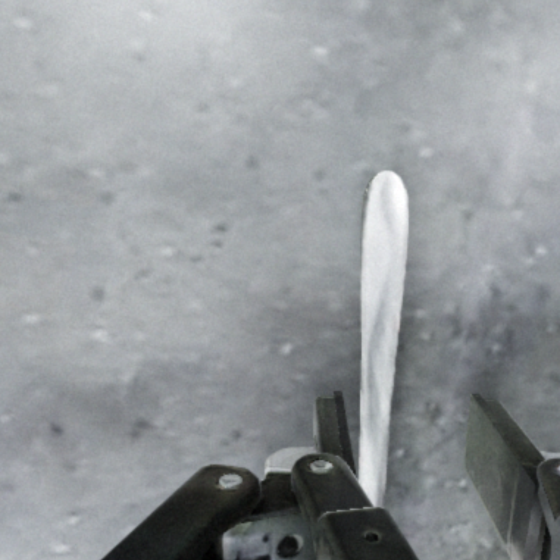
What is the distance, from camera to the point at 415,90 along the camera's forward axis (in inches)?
6.17

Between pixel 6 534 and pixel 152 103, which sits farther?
pixel 6 534

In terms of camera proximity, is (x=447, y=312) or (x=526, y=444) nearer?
(x=526, y=444)

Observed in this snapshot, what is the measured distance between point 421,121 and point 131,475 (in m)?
0.13

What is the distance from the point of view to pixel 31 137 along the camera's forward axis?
159 mm

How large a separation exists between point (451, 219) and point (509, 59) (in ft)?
0.13

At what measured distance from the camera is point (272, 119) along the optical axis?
15.8 cm

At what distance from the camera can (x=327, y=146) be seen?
15.9cm

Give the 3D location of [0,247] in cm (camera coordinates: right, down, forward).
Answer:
(-7.6, -0.8, 16.5)

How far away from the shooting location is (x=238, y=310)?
168mm

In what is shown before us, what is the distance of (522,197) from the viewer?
16.2 cm

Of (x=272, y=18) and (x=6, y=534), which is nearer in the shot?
(x=272, y=18)

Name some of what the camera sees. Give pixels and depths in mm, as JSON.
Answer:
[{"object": "silver fork", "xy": [393, 219], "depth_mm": 160}]

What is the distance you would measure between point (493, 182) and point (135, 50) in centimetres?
9.7

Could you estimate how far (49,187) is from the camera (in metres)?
0.16

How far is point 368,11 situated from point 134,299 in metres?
0.10

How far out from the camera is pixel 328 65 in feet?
0.51

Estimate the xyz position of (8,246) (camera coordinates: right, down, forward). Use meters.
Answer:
(-0.074, -0.009, 0.165)
